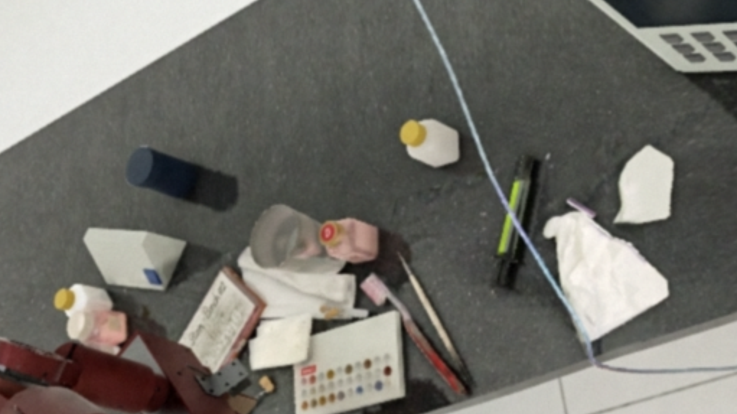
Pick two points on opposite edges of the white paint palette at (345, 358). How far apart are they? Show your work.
True span ~ 9.5 cm
Opposite edges: (337, 327), (358, 408)
Span in pixels = sqrt((358 - 337)**2 + (408 - 327)**2) = 84 px
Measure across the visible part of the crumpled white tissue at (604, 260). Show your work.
True span ~ 8.2 cm
Opposite edges: (561, 286), (631, 245)
Span in pixels = sqrt((631 - 561)**2 + (286 - 245)**2) = 81 px
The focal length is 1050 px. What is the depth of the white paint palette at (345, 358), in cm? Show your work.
Depth = focal length * true span / span in pixels = 1050 * 9.5 / 84 = 118.8 cm
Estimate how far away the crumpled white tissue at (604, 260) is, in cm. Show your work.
Depth = focal length * true span / span in pixels = 1050 * 8.2 / 81 = 106.3 cm
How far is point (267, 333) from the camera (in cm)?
123.8
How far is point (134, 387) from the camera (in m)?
0.925
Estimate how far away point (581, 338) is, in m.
1.007
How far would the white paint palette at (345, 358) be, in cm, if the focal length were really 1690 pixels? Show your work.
Depth = focal length * true span / span in pixels = 1690 * 9.5 / 84 = 191.1 cm
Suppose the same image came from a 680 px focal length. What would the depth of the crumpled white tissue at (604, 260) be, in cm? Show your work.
Depth = focal length * true span / span in pixels = 680 * 8.2 / 81 = 68.8 cm
